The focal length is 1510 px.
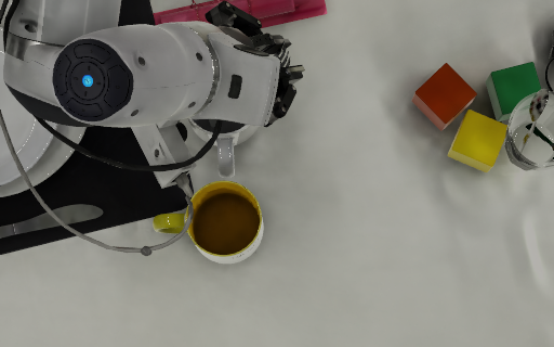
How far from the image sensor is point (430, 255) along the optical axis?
1687 millimetres

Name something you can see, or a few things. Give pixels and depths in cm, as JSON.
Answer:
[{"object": "red cube", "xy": [445, 101], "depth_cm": 166.0}, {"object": "yellow cube", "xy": [482, 137], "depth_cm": 165.4}]

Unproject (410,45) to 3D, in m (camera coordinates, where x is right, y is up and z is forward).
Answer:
(0.153, 0.146, 1.720)

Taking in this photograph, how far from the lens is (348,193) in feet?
5.568

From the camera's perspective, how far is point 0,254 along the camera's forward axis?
66.50 inches

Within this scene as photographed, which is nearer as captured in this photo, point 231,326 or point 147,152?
point 147,152

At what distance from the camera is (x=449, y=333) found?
1675 millimetres

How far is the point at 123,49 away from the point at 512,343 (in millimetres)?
648

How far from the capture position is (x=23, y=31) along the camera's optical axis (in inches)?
51.53

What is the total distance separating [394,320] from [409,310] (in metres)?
0.020

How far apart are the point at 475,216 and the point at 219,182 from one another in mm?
301

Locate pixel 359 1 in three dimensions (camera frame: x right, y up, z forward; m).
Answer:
(0.095, 0.197, 1.727)

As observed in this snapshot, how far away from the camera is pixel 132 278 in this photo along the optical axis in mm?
1686

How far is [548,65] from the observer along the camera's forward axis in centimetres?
170.1

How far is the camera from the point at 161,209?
169.4cm

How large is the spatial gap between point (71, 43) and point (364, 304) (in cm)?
56.7

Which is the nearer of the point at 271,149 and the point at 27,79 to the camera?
the point at 27,79

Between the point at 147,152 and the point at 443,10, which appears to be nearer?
the point at 147,152
